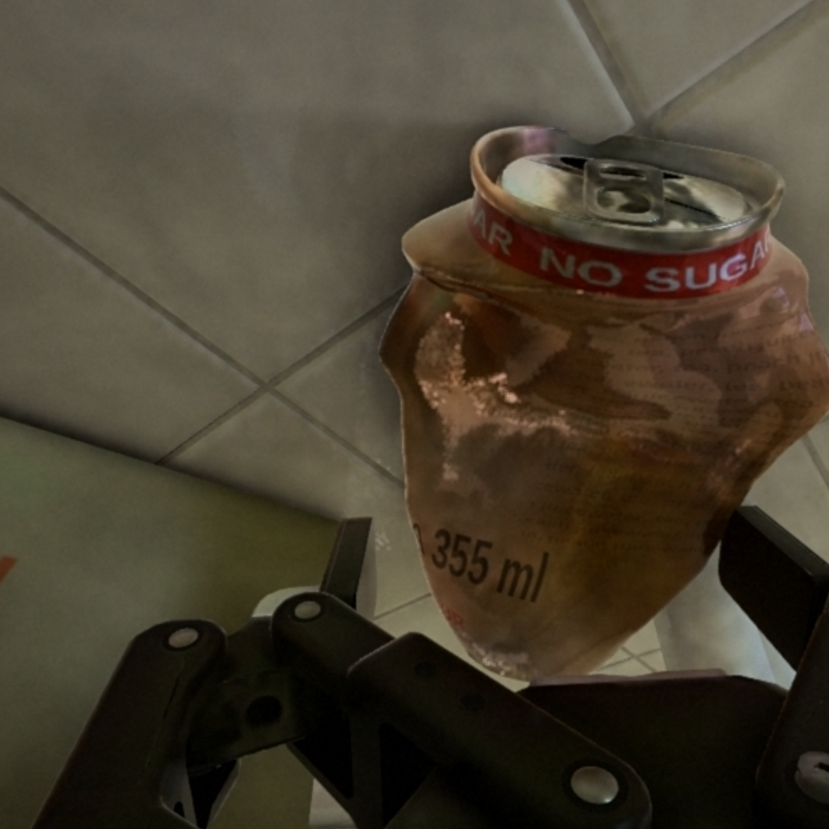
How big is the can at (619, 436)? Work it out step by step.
Real span ≈ 12.1 cm
Edges: (566, 130), (652, 619)
Span in pixels = √((652 - 566)² + (619 - 130)²) = 497 px
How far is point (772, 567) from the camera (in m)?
0.135
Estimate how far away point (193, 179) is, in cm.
13.0
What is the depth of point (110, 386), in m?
0.167
